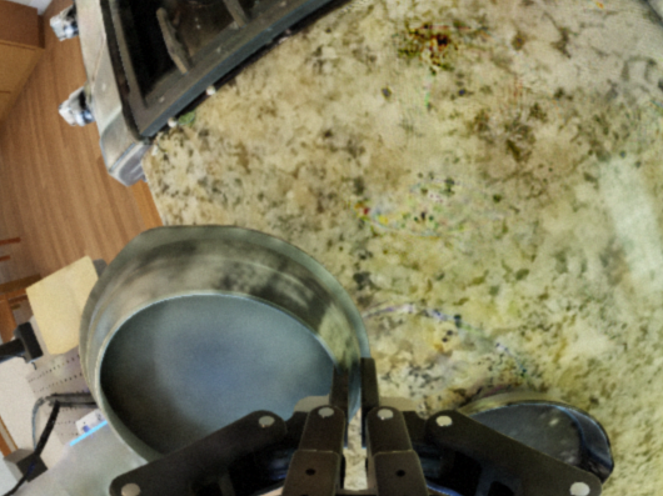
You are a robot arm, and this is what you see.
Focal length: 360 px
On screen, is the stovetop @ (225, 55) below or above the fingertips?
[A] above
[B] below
[A]
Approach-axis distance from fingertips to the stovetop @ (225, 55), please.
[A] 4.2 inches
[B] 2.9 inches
[A]
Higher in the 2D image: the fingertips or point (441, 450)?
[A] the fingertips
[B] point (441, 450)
[A]
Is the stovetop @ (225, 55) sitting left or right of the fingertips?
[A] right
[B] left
[B]
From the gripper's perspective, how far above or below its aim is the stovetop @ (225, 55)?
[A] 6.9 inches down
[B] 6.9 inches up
[B]
